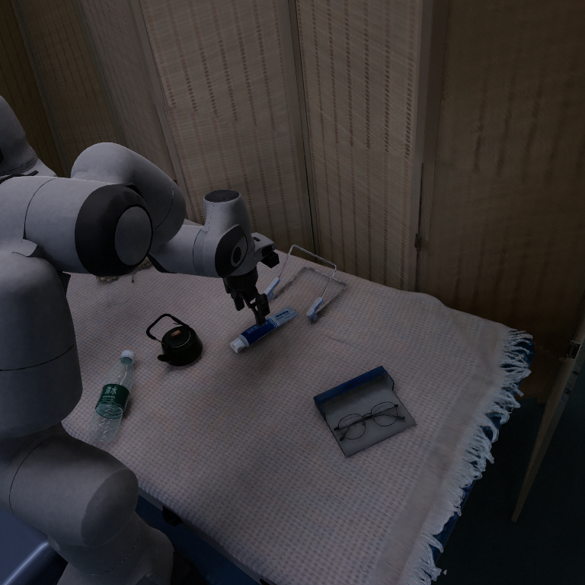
**Question:** Ranking the silver metal folding stand and the black rimmed eyeglasses by distance from the camera, which comes out farther? Answer in a sentence.
**Answer:** Of the silver metal folding stand and the black rimmed eyeglasses, the one with the larger depth is the silver metal folding stand.

**Question:** If I drew a straight line from the black rimmed eyeglasses seen at column 346, row 426 to the clear plastic water bottle seen at column 110, row 410, how long would it be? Answer in a sentence.
**Answer:** The segment joining the black rimmed eyeglasses seen at column 346, row 426 and the clear plastic water bottle seen at column 110, row 410 has a length of 505mm.

**Question:** What's the actual width of the dark round container? Answer in a sentence.
**Answer:** The width of the dark round container is about 138mm.

**Question:** Looking at this picture, how long is the clear plastic water bottle seen at column 110, row 410? Answer in a sentence.
**Answer:** A ruler laid along the clear plastic water bottle seen at column 110, row 410 would read about 208mm.

**Question:** Looking at the clear plastic water bottle seen at column 110, row 410, how wide is it? Answer in a sentence.
**Answer:** The clear plastic water bottle seen at column 110, row 410 has a width of 61mm.

